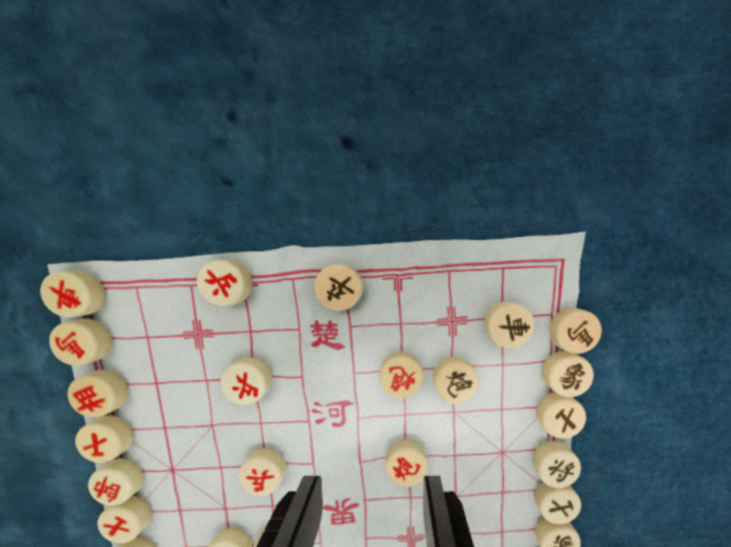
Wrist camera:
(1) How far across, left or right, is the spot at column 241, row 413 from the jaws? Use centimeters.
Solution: 8.4 left
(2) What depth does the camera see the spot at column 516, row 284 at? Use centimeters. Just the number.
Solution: 14.4
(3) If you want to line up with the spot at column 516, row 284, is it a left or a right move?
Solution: right
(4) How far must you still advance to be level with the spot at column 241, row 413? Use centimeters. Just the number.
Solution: 5.0
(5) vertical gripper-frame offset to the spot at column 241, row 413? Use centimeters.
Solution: 0.7 up
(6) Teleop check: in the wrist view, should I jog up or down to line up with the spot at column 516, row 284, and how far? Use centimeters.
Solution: 8.6 up
